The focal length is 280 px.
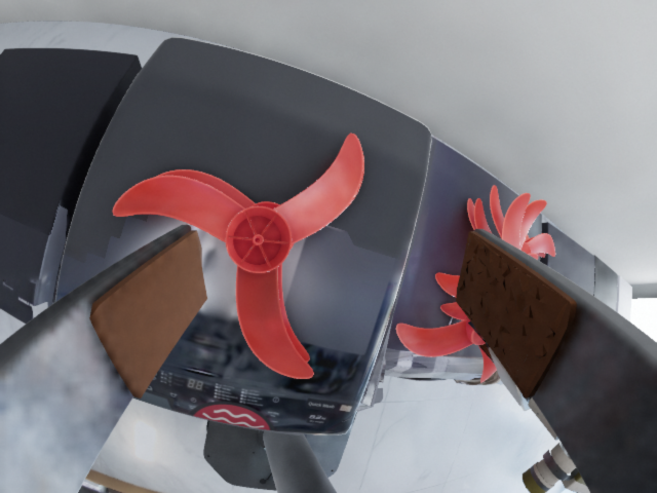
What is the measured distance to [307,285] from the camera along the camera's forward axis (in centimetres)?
40.5

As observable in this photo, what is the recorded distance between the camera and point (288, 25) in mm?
1187

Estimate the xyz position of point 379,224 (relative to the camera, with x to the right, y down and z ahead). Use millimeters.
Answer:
(80, -35, 439)

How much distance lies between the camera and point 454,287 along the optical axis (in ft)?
2.001

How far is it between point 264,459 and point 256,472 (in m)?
0.082

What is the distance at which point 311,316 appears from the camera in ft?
1.336

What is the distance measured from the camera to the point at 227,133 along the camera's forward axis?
1.216 ft

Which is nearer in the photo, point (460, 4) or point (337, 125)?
point (337, 125)

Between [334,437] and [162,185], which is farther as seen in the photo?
[334,437]

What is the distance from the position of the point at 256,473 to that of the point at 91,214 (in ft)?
3.683

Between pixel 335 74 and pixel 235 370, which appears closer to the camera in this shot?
pixel 235 370

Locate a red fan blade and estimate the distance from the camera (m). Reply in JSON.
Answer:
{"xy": [434, 344], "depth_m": 0.490}

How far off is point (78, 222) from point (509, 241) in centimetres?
79.3

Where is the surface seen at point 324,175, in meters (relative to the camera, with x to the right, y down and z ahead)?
(-0.005, -0.090, 0.350)

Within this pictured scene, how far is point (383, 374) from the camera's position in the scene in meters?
0.560

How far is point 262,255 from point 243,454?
98.8 cm

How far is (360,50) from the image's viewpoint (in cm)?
127.4

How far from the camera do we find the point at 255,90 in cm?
38.3
